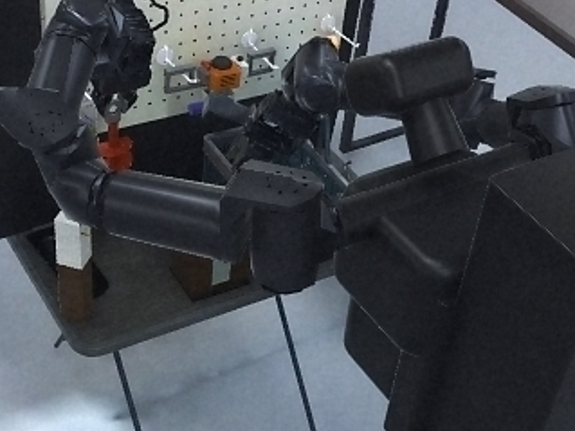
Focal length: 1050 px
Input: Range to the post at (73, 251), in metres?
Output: Around 1.82 m.
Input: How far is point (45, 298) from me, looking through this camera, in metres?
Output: 1.97 m, roughly.
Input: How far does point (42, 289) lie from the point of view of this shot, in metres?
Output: 1.99 m from the camera.
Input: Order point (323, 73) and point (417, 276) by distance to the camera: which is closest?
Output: Point (417, 276) is closest.
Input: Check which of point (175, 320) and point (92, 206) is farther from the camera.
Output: Point (175, 320) is farther.
